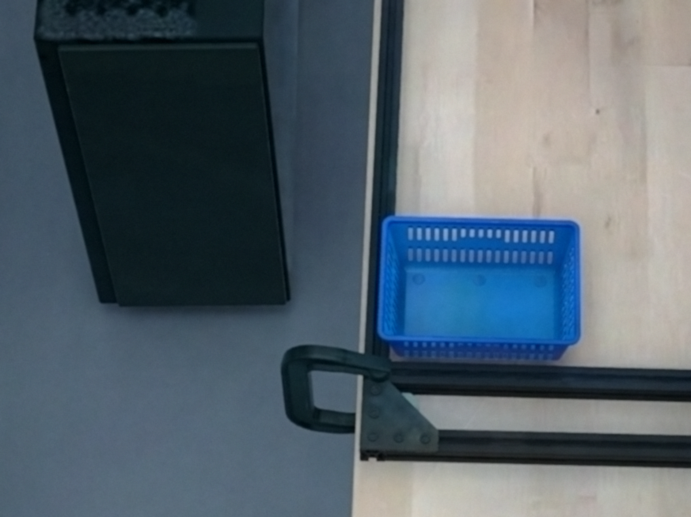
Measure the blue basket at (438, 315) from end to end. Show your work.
Physical size ≈ 15.6 cm
Edge pixels: (379, 286), (580, 290)
Size in the image = √((580 − 379)² + (290 − 286)²) = 201 px
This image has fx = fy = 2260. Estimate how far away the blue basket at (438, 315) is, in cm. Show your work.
Distance from the camera = focal length × physical size / size in the image = 2260 × 15.6 / 201 = 175.4 cm
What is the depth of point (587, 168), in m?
1.879
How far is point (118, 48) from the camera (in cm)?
230.8
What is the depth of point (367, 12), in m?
3.021
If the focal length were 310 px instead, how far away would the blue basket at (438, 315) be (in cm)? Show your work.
Distance from the camera = focal length × physical size / size in the image = 310 × 15.6 / 201 = 24.1 cm
